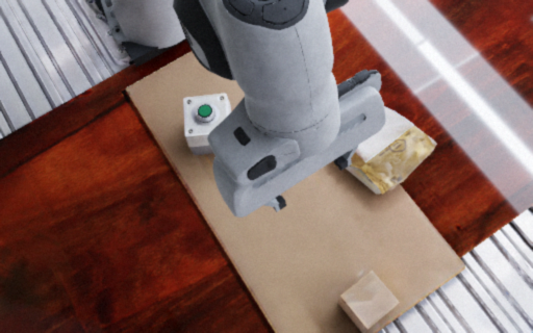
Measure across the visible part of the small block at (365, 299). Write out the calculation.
Physical size: about 5.7 cm
Endpoints: (353, 285), (381, 318)
Apparent size = sqrt((381 - 353)^2 + (318 - 285)^2) = 43 px
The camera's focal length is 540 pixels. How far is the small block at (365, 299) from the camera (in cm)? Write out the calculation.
Depth = focal length * physical size / apparent size = 540 * 5.7 / 43 = 71.6 cm
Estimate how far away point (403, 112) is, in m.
0.921
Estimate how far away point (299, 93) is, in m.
0.442
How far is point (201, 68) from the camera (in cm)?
96.4
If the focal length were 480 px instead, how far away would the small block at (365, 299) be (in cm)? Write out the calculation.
Depth = focal length * physical size / apparent size = 480 * 5.7 / 43 = 63.6 cm
